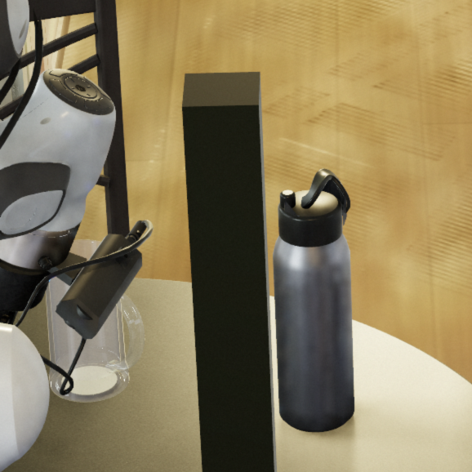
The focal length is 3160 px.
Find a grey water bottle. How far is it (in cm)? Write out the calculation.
Location: (313, 372)
Opposite edges: (276, 334), (352, 331)
Size in pixels = sqrt((352 - 276)^2 + (334 - 331)^2) = 76 px
Real size ≈ 8.0 cm
Distance from the camera = focal length * real size / size in pixels = 3160 * 8.0 / 76 = 332.6 cm
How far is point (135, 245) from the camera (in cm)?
289.0
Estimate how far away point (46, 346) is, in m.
3.48
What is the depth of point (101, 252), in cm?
290.1
